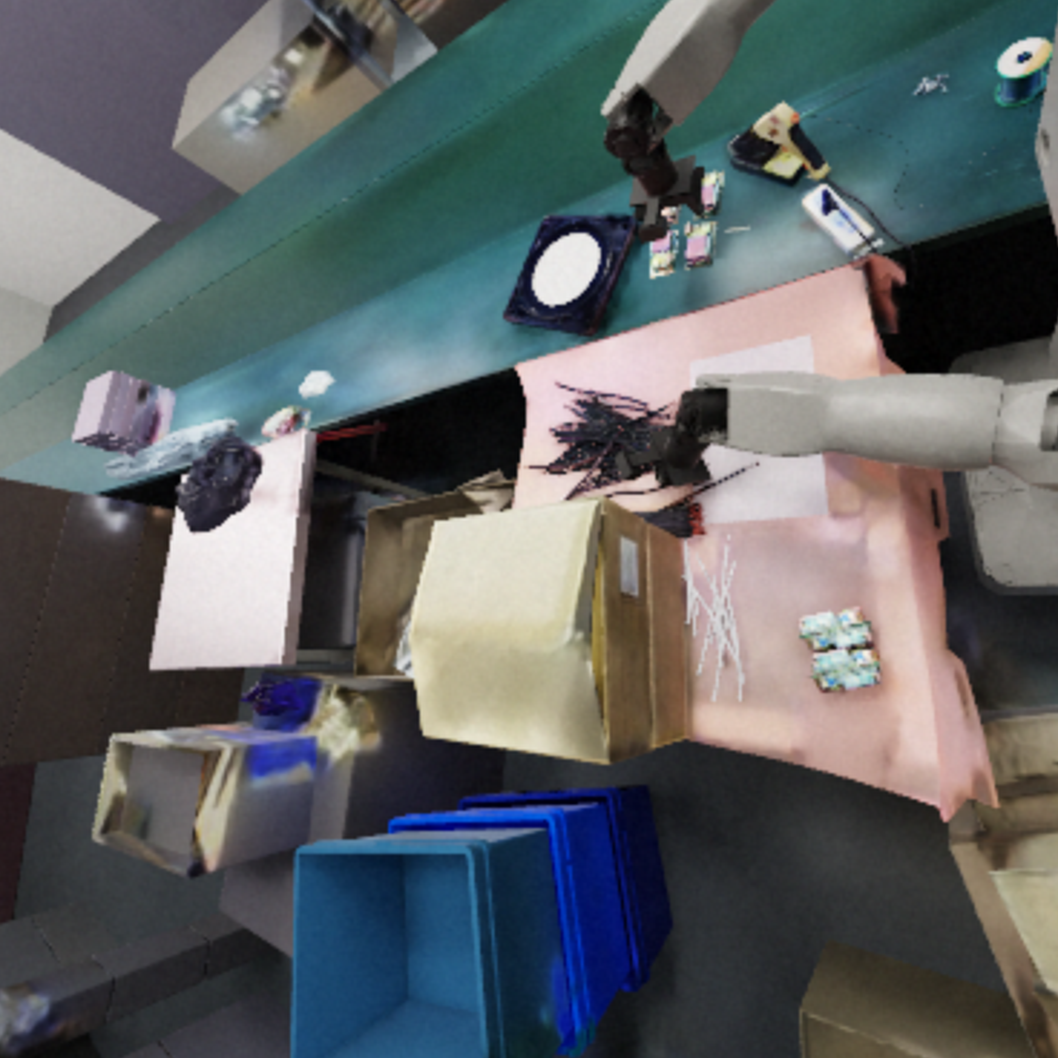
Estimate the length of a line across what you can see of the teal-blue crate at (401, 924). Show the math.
True span ≈ 54.7 cm
Edge pixels: (293, 991), (566, 991)
Span in the image = 566 - 293 = 273 px
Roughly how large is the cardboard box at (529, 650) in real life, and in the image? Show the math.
True span ≈ 32.2 cm
Edge pixels: (529, 506), (529, 752)
Span in the image = 752 - 506 = 246 px
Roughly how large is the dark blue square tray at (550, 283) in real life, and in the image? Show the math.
True span ≈ 26.2 cm
Edge pixels: (547, 330), (593, 215)
Span in the image = √((593 - 547)² + (330 - 215)²) = 124 px
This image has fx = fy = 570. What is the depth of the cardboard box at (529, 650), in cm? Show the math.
Distance from the camera = focal length × true span / span in the image = 570 × 32.2 / 246 = 74.6 cm
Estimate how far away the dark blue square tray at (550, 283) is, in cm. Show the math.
Distance from the camera = focal length × true span / span in the image = 570 × 26.2 / 124 = 120.4 cm
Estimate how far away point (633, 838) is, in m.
1.455
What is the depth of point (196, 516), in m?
1.824
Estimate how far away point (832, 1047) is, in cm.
105.5
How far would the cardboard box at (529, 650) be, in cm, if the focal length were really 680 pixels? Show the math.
Distance from the camera = focal length × true span / span in the image = 680 × 32.2 / 246 = 89.0 cm
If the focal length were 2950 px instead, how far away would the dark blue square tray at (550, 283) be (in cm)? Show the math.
Distance from the camera = focal length × true span / span in the image = 2950 × 26.2 / 124 = 623.3 cm
